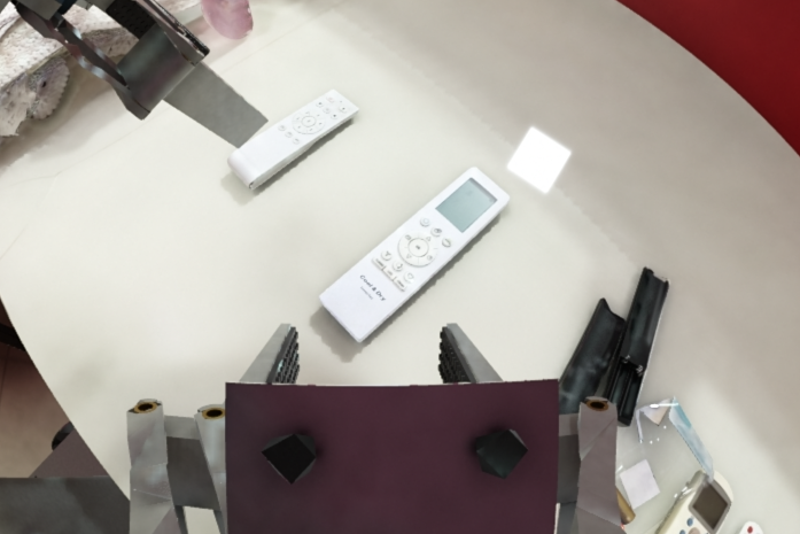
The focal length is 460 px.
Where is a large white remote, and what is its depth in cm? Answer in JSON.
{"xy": [358, 291], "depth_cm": 36.4}
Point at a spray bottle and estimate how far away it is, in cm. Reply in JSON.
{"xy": [234, 14], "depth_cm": 46.2}
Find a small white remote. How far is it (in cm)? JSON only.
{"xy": [256, 159], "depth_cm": 41.1}
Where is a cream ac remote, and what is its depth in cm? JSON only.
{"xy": [707, 511], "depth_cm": 27.7}
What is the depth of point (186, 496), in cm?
10.0
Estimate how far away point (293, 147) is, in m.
0.418
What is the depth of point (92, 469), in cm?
72.8
